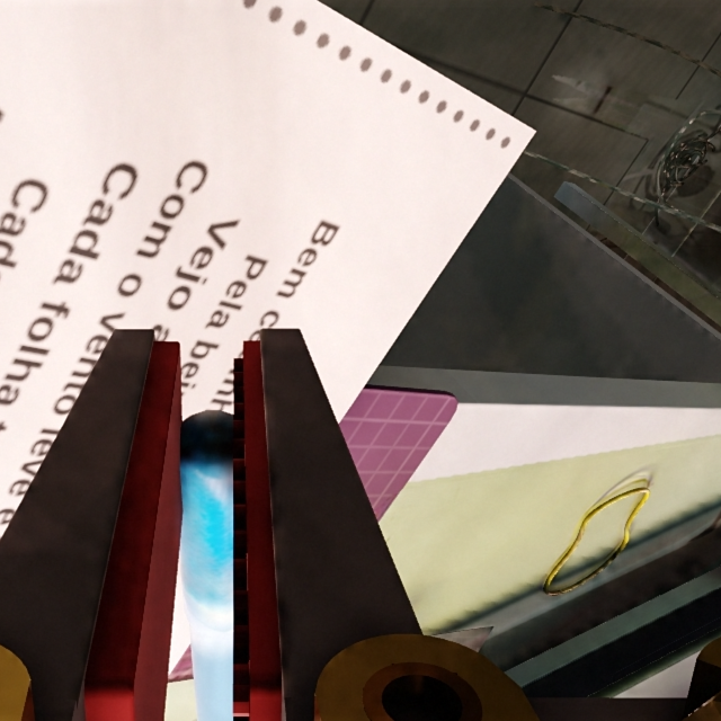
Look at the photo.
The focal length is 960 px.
The yellow rubber band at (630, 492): how far above or below the gripper axis, as the wrist camera sees it (centimetres)? Round it. Answer in JSON. Count up as positive.
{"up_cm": -15}

In the approach direction, what's the distance between the fingertips and the yellow rubber band (centimetres)? Round it. Answer in JSON.
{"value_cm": 24}

Relative to the gripper, is the yellow rubber band on the left? Answer in JSON.
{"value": false}

